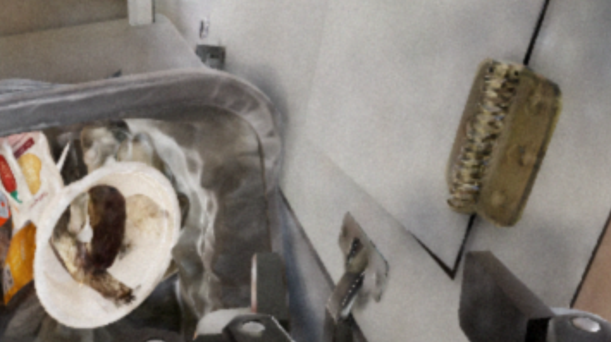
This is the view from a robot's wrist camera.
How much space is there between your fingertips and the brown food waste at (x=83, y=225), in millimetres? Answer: 409 mm
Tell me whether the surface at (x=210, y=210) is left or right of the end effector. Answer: left
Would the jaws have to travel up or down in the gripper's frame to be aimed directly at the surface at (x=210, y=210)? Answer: down
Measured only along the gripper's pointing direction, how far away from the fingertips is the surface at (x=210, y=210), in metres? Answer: 0.319 m
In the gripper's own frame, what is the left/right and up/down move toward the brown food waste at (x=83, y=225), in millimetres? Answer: 166 mm to the left; 118 mm down
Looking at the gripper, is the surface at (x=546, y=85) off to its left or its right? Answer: right
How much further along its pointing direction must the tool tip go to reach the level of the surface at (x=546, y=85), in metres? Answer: 0.040 m
